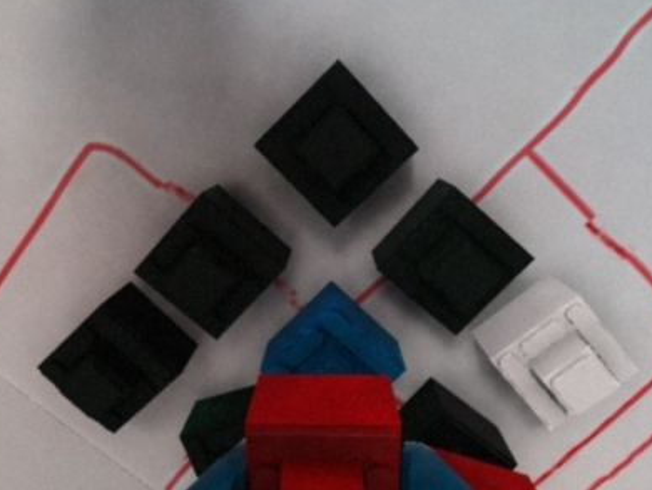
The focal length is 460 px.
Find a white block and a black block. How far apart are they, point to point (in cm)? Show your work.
White block: pixel (539, 330), depth ≈ 13.5 cm
Black block: pixel (129, 370), depth ≈ 13.7 cm
Gap across the image ≈ 12.2 cm
Depth gap = 13.7 − 13.5 = 0.2 cm
Distance = √(gap across the image² + depth gap²) = √(12.2² + 0.2²) = 12.2 cm
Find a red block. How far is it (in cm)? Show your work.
Location: (326, 444)
Edge pixels: (247, 470), (399, 470)
Span in the image = 399 − 247 = 152 px
Real span ≈ 3.1 cm
Distance from the camera = focal length × real span / span in the image = 460 × 3.1 / 152 = 9.4 cm
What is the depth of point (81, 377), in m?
0.129
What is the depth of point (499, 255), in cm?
12.8
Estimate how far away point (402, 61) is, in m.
0.137
